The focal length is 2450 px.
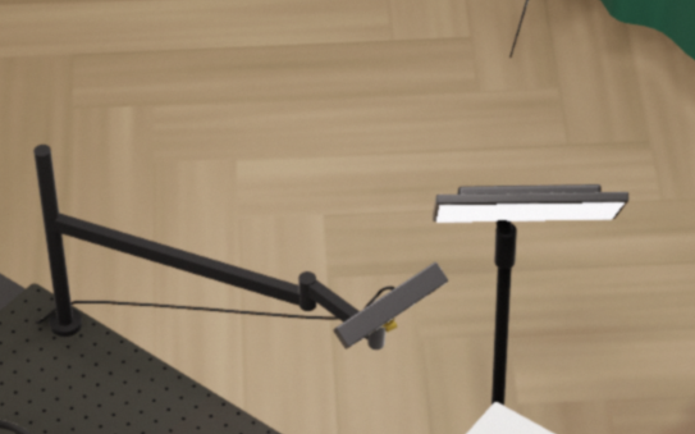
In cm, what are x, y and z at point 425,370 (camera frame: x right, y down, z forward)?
(15.9, 31.3, 500.8)

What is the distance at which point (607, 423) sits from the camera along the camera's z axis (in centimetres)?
490.9

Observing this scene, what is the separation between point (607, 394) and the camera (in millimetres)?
4959

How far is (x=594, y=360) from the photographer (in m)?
5.02

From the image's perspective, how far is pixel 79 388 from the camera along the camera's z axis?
3818 millimetres

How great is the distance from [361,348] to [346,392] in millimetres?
120

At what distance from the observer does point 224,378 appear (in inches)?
196.79

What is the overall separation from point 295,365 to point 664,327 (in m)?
0.77

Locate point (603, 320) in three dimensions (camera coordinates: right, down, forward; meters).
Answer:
(0.531, 0.215, 5.097)

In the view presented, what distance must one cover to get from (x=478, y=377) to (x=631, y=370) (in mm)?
314

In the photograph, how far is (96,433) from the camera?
12.320ft

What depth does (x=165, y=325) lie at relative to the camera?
5.10 meters

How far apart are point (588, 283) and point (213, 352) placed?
31.68 inches

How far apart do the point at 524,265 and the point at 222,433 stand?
1574mm

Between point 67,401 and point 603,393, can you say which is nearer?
point 67,401

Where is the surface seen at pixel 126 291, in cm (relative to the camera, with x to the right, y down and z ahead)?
(-46.6, 15.6, 516.6)

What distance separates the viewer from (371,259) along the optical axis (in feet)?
17.14

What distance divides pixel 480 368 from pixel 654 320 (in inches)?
15.23

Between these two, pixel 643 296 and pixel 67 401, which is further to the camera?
pixel 643 296

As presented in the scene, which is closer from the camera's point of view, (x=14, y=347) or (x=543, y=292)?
(x=14, y=347)

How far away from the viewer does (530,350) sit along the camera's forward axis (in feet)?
16.55
